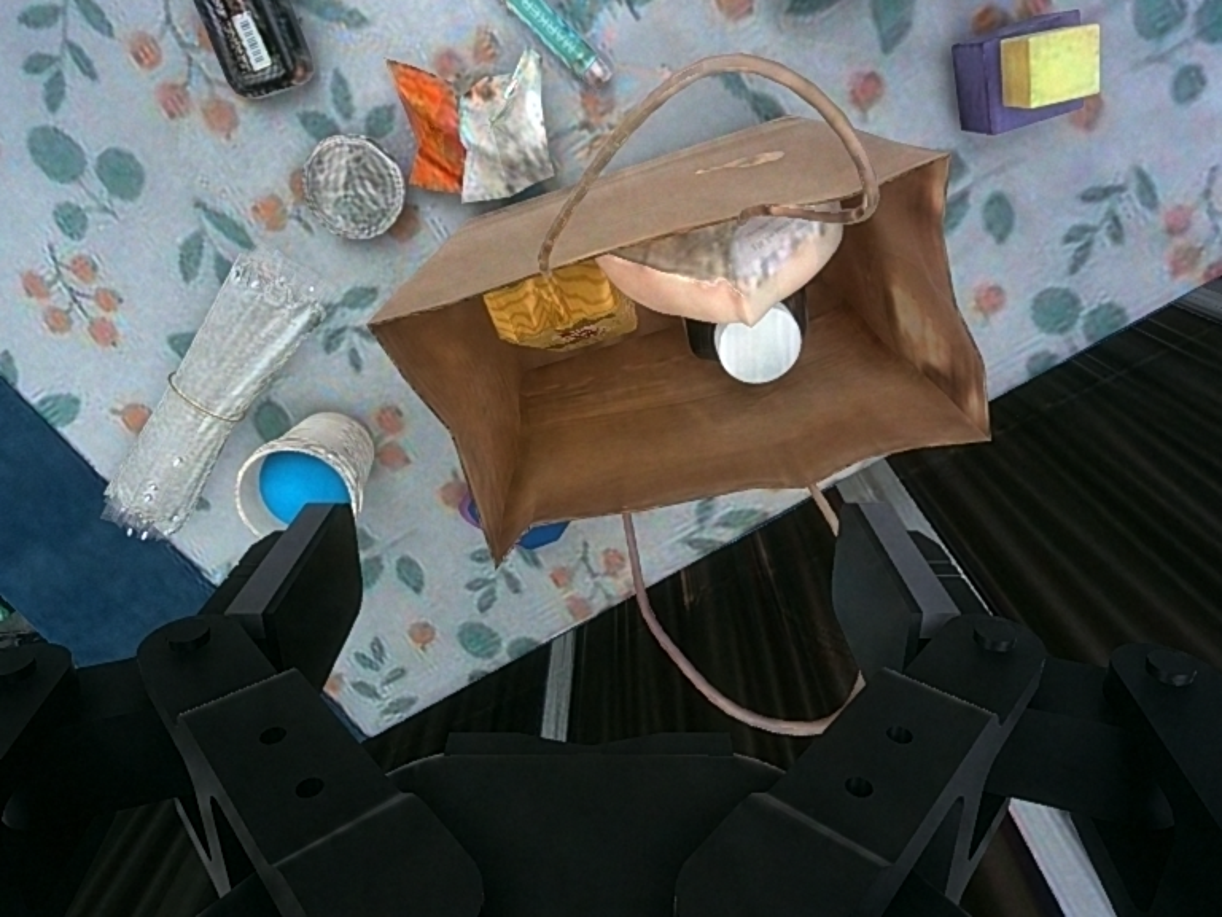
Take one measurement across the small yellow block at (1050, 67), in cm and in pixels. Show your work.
Physical size: about 3.5 cm
Edges: (1047, 30), (1054, 103)
Apparent size = sqrt((1054 - 1047)^2 + (103 - 30)^2) = 73 px
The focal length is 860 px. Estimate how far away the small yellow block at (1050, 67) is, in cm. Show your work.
Distance = focal length * physical size / apparent size = 860 * 3.5 / 73 = 41.2 cm
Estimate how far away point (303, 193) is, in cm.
50.8
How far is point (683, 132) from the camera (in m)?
0.519
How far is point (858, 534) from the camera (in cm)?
13.9
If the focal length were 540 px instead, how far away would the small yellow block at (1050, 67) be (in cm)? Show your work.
Distance = focal length * physical size / apparent size = 540 * 3.5 / 73 = 25.9 cm
